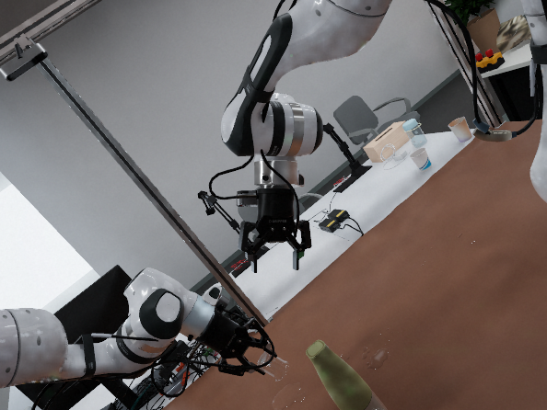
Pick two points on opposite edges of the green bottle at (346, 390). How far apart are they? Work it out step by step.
Physical size ≈ 6.9 cm
Edge pixels: (334, 401), (362, 378)
Apparent size = √((362 − 334)² + (401 − 378)²) = 36 px
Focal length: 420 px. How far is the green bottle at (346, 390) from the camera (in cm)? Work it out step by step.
Distance = focal length × physical size / apparent size = 420 × 6.9 / 36 = 80.5 cm
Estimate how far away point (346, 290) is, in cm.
133.9
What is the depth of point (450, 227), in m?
1.27
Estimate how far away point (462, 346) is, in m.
0.87
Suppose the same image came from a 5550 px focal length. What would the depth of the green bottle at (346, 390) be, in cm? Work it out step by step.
Distance = focal length × physical size / apparent size = 5550 × 6.9 / 36 = 1063.8 cm
